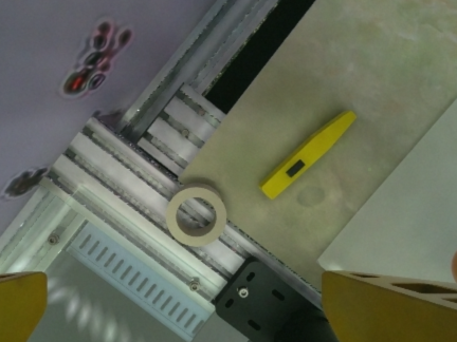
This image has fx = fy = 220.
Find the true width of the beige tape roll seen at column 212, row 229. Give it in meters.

Just about 0.059 meters.

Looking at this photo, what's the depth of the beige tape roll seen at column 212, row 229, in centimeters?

That's 21.7 centimeters.

